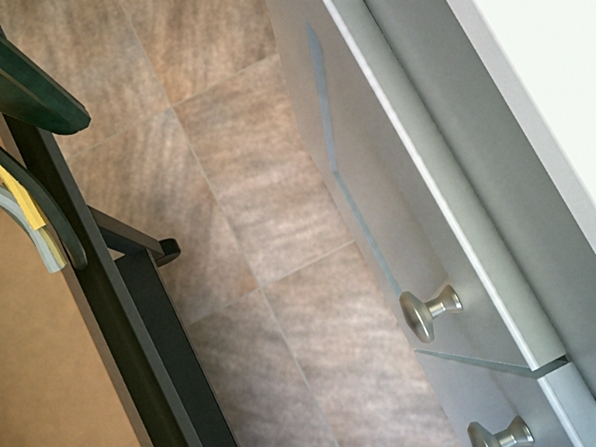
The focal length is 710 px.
- Based on this photo, what's the distance between the spot at x=188, y=165 and the cabinet door at x=351, y=136?
- 58.4 cm
- Based on this photo, what's the distance between the spot at x=230, y=177 and the spot at x=451, y=414?
- 46.8 cm
- Based on this photo, what's the distance between the spot at x=214, y=132 and the spot at x=96, y=35?
- 24.6 cm
- Based on this photo, what's the distance between the spot at x=237, y=173 and the spot at x=560, y=63?
- 89.4 cm
- For this image, determine the depth of the spot at x=560, y=63.
- 16.3 cm
- I'd like to know how much farther the spot at x=230, y=177 is than the spot at x=451, y=414 from where the camera is.
- 26.6 cm
